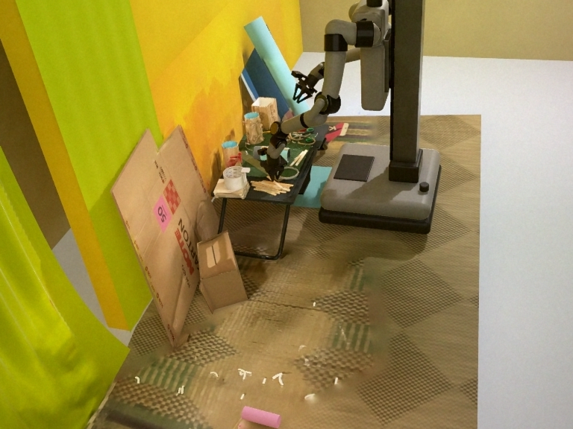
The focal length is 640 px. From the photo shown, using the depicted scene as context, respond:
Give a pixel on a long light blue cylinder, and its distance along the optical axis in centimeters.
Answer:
[280,71], 335.1 centimeters

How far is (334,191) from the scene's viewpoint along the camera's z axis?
278.1cm

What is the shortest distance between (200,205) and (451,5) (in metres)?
2.24

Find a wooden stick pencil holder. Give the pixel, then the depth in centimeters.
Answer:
(227, 150), 284.3 centimeters

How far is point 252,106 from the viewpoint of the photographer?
314.9cm

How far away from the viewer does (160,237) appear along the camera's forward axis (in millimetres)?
2411

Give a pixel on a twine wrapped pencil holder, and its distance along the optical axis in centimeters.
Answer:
(257,135), 307.5 centimeters

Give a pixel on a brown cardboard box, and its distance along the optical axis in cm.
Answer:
[220, 292], 251.0 cm

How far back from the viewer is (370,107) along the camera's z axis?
8.556 ft

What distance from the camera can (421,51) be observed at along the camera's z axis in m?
2.49

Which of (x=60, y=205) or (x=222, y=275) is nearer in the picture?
(x=222, y=275)

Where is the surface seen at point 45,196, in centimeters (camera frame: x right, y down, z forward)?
(-107.2, -7.8, 286.4)

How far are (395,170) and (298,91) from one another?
0.89m

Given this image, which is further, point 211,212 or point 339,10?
point 339,10

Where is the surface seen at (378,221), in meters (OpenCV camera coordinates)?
(0.393, 0.030, 2.751)

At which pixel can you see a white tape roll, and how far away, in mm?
[233, 173], 2809 mm

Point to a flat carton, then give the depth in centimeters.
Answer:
(170, 176), 257.2 centimeters

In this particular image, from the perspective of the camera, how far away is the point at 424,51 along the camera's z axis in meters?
4.22

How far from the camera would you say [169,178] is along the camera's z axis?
2.56 metres

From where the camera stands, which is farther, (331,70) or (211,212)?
(211,212)

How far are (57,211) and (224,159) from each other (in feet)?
2.68

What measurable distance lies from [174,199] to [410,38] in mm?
1107

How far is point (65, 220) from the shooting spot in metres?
3.02
